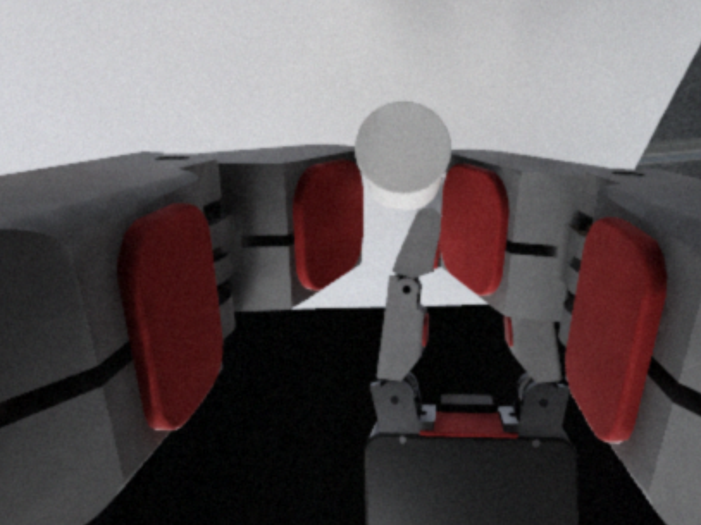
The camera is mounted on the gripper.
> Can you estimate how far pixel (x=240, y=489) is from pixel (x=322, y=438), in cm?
Straight line: 32.6 centimetres.
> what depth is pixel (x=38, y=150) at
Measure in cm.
About 32.7 centimetres.
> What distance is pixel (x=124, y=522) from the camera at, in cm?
Roughly 156.3 centimetres from the viewpoint.
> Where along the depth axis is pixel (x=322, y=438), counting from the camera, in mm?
Maybe 1600 millimetres.
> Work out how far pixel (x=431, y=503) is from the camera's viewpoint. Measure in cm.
Somewhere near 31.1 centimetres.
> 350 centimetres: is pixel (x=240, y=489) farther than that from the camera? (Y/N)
N
